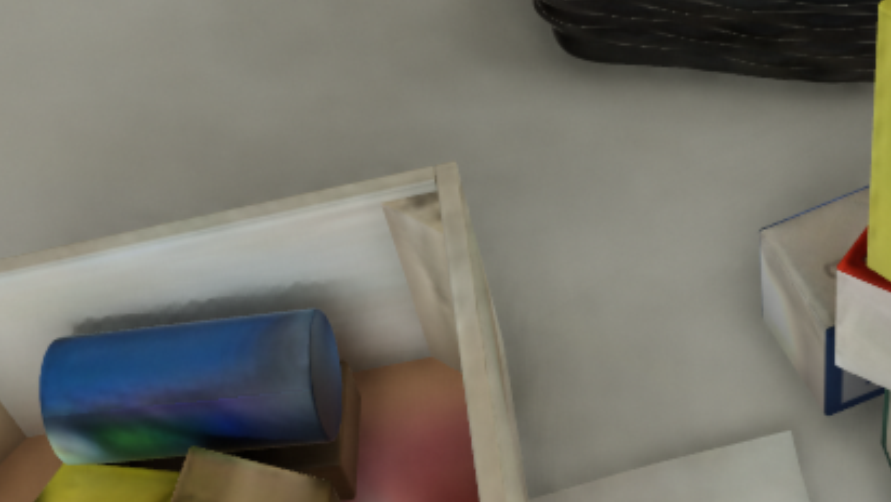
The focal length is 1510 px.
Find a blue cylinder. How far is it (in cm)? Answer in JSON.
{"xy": [219, 377], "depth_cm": 30.3}
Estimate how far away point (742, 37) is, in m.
0.37
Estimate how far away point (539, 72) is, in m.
0.40
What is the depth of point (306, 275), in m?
0.32
